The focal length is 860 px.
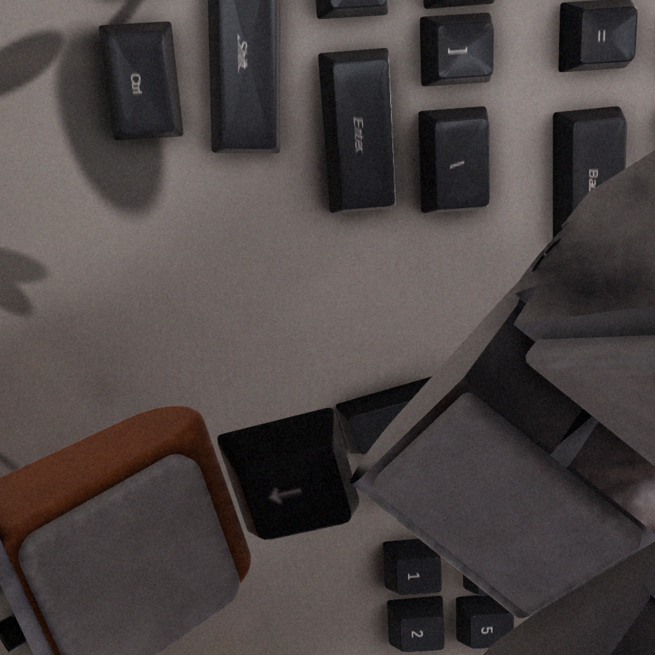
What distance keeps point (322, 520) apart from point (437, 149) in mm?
125

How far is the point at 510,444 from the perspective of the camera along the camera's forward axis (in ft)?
0.314

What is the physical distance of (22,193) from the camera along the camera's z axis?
0.735ft

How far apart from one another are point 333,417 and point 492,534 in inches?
1.19

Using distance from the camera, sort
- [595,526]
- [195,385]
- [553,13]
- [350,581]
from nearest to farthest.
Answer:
[595,526], [553,13], [195,385], [350,581]

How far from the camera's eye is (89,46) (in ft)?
0.701

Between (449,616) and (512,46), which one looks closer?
(512,46)

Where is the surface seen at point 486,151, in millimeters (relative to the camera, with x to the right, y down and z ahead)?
(41, -45, 220)

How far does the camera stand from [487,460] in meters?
0.098

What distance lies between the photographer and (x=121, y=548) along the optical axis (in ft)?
0.338

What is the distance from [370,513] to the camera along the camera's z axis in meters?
0.262

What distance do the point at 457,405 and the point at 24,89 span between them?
16.5 centimetres

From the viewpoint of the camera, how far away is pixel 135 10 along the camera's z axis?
211mm

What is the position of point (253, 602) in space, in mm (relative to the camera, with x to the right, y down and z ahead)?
(-23, 87, 270)

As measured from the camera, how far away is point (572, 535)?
98mm

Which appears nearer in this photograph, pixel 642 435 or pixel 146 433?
pixel 642 435

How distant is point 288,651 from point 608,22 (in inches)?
8.20

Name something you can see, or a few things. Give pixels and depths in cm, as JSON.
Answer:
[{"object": "keycap", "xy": [358, 157], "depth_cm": 21.9}]
